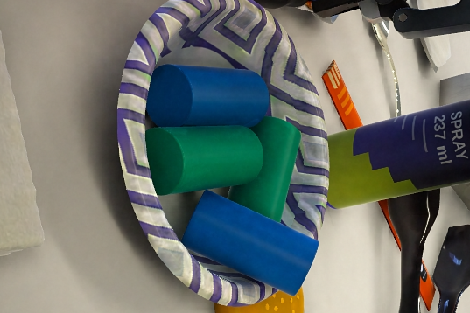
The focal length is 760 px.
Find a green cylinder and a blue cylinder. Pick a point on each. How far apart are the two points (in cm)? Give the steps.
Green cylinder: pixel (235, 156), depth ≈ 35.2 cm
Blue cylinder: pixel (249, 250), depth ≈ 34.8 cm
Gap across the image ≈ 4.4 cm
Depth gap = 35.2 - 34.8 = 0.4 cm
Distance = √(gap across the image² + depth gap²) = √(4.4² + 0.4²) = 4.4 cm
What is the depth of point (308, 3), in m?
0.495
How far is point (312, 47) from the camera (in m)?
0.536
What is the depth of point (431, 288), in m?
0.653
